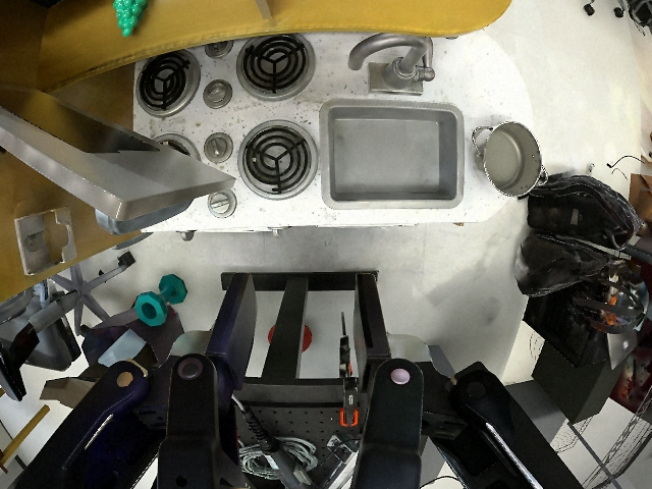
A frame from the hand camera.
How far must I push the gripper forward so the fingertips line up with the microwave door at x=87, y=154? Answer: about 3.5cm
Does the microwave door at x=87, y=154 appear on the left or right relative to the tool tip? Answer: left
What's the spacing between the jaw tips and the spot at pixel x=139, y=13? Answer: about 31.2cm
